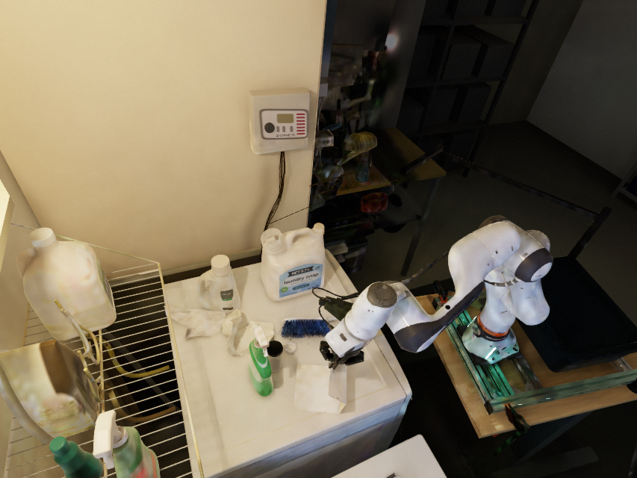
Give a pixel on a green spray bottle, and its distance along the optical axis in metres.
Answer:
[125,450], 0.610 metres

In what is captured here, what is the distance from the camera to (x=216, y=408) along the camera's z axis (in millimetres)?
1115

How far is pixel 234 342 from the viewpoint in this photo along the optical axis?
1.267m

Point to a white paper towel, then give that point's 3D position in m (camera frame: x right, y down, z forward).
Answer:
(311, 379), at (-0.023, 0.436, 1.204)

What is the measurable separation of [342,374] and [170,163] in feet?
2.790

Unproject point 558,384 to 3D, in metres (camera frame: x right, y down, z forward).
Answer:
(0.944, 0.571, 1.511)

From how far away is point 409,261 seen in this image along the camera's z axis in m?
2.844

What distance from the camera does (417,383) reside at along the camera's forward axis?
7.596 feet

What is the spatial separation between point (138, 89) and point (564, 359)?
1.666 meters

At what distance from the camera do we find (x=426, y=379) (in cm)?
233.7

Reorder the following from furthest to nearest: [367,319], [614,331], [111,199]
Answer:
[614,331], [111,199], [367,319]

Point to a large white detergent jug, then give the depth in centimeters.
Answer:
(298, 270), 133.7 centimeters

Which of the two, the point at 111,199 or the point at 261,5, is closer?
the point at 261,5

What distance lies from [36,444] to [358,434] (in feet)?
2.866

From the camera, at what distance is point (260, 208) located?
1.516 metres

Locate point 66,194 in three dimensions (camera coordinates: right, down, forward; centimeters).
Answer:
(-76.9, -13.6, 118.7)

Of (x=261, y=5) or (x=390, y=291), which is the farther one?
(x=261, y=5)

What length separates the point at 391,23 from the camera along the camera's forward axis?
7.193 ft

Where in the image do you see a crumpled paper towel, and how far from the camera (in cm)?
(194, 320), 129.4 cm

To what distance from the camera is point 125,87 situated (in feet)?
3.457

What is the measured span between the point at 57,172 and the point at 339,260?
59.29 inches
